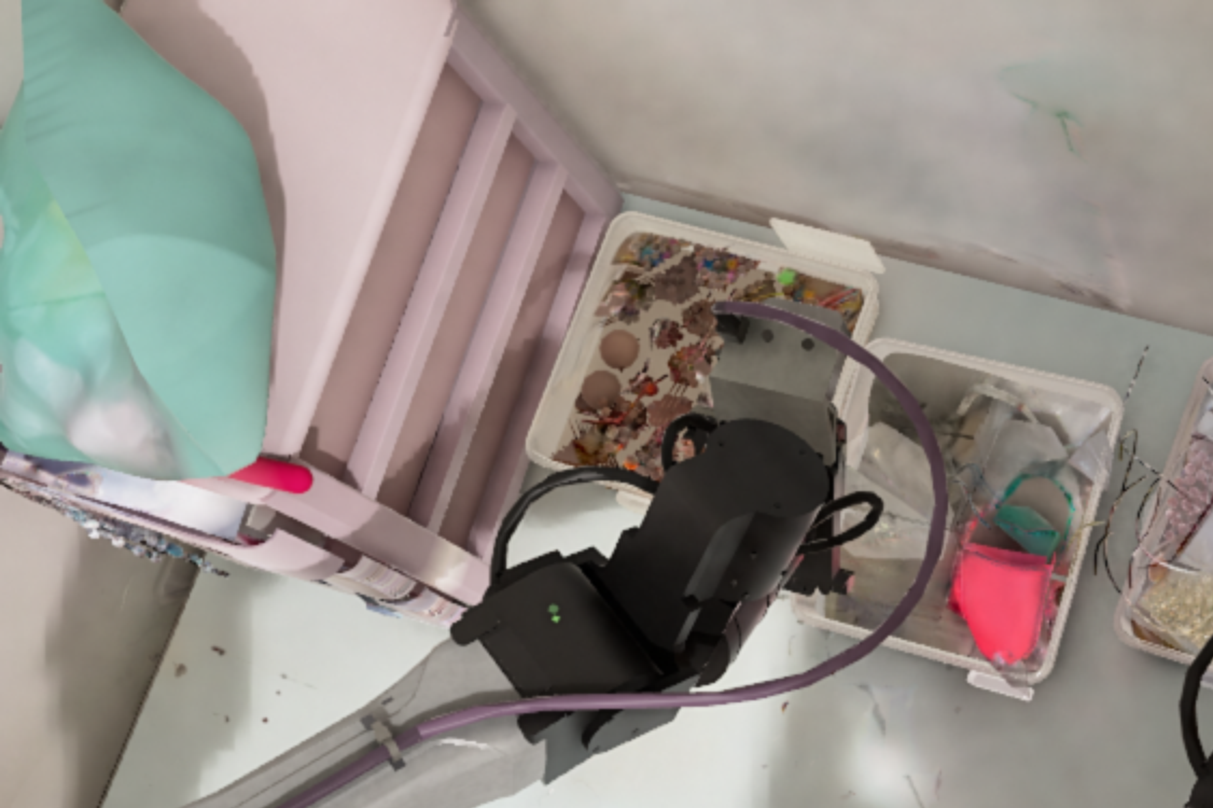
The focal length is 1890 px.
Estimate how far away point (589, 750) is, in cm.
81.0
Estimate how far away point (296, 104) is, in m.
0.954
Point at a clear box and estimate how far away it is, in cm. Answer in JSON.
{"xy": [998, 681], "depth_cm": 97.5}
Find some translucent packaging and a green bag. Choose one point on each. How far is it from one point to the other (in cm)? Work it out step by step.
Translucent packaging: at (1011, 432), depth ≈ 100.1 cm
Green bag: at (145, 186), depth ≈ 82.7 cm
Difference in the image plane ≈ 42.2 cm
Depth difference = 100.1 - 82.7 = 17.4 cm
Straight-line distance = sqrt(difference in the image plane^2 + depth difference^2) = sqrt(42.2^2 + 17.4^2) = 45.6 cm
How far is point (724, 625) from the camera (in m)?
0.833
